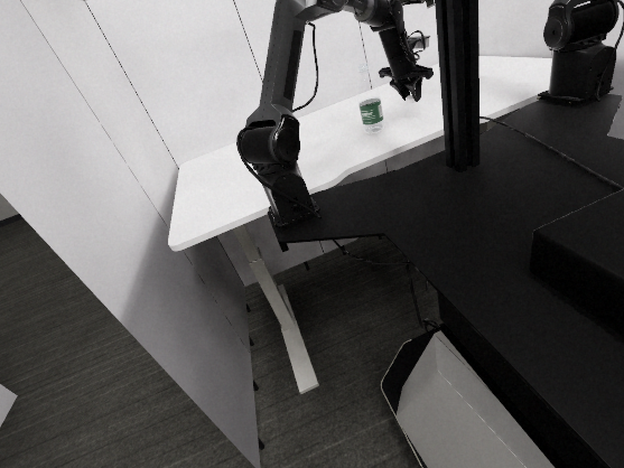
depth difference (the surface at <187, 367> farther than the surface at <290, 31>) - 22.6 cm
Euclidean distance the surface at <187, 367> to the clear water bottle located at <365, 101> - 77.7 cm
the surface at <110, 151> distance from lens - 74.7 cm
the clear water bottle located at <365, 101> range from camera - 83.9 cm
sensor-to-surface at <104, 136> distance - 74.8 cm
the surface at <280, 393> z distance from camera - 117.5 cm
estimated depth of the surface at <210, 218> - 76.1 cm
